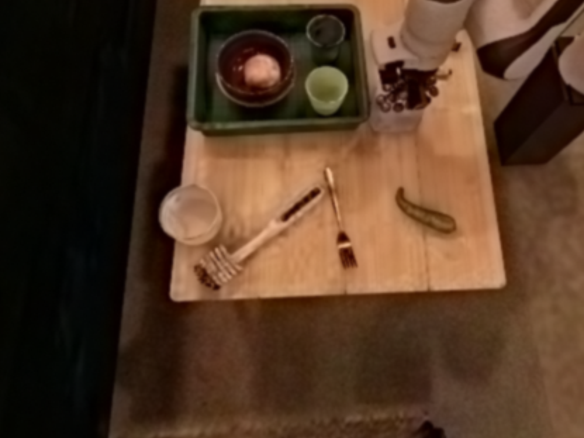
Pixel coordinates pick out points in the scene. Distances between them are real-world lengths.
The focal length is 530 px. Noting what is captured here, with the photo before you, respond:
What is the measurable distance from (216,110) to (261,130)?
0.363 ft

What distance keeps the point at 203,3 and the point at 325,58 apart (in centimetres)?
31.0

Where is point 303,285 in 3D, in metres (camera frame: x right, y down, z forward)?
(0.022, 0.113, 0.980)

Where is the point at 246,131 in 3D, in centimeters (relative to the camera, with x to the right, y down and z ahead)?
(-8.6, -16.7, 102.4)

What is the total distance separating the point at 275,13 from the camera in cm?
104.8

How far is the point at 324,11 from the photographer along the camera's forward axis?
104.4 cm

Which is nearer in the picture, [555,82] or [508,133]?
[555,82]

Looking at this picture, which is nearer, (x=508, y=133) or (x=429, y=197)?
(x=429, y=197)

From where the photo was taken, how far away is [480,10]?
0.682 meters

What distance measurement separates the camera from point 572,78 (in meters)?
1.029

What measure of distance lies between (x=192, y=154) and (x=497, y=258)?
2.005ft

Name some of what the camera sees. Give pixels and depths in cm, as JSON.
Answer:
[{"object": "white cup", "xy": [189, 203], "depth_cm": 101.8}]

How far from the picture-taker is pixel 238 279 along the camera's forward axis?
0.988 metres

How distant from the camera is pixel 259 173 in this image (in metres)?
1.033

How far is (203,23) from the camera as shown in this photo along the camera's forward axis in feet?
3.508

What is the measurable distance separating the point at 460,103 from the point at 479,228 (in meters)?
0.269

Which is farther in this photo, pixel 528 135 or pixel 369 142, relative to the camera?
pixel 528 135

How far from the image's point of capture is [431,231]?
39.06 inches
